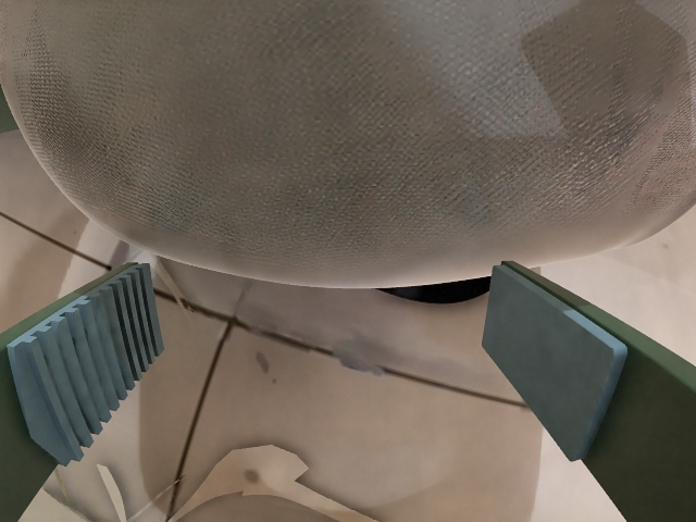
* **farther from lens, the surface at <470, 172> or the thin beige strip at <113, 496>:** The thin beige strip at <113, 496>.
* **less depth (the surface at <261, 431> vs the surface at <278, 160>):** The surface at <278, 160>.
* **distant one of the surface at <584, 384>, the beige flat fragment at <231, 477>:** The beige flat fragment at <231, 477>.
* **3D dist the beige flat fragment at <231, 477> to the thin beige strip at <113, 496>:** 7.8 cm.
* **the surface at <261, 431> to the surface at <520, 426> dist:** 14.3 cm.
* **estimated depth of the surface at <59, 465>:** 15.1 cm.
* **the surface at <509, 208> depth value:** 7.2 cm.
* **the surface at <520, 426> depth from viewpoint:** 17.3 cm.
